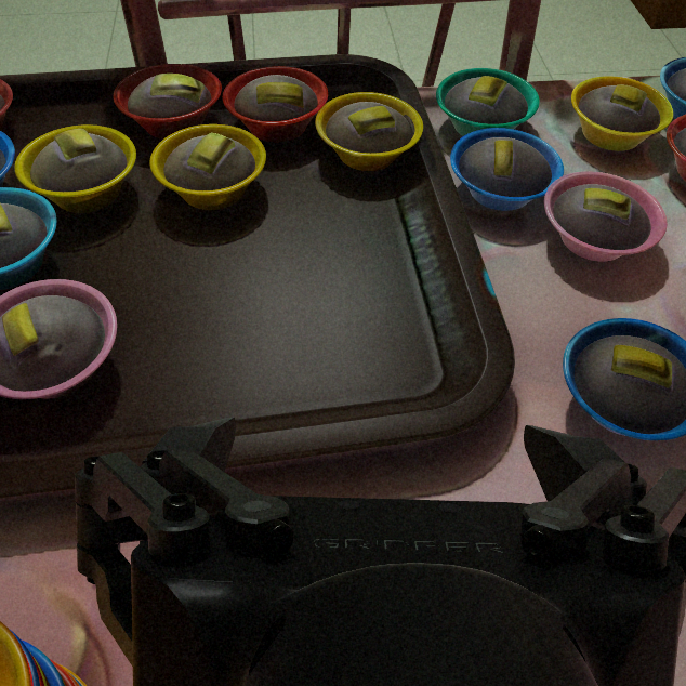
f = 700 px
Input: Need to know the nearer one: the point at <340, 280> or the pink cup at <76, 338>. Answer in JSON.
Output: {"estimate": "pink cup at <76, 338>"}
Input: I want to know how far the point at <353, 278> is from the camera. Give it in m. Answer in JSON.
Output: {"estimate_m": 0.442}
Input: Which of the cupcake at <622, 363> and the yellow cup at <97, 175> is at the front, depth-wise? Answer in JSON.
Output: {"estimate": "cupcake"}
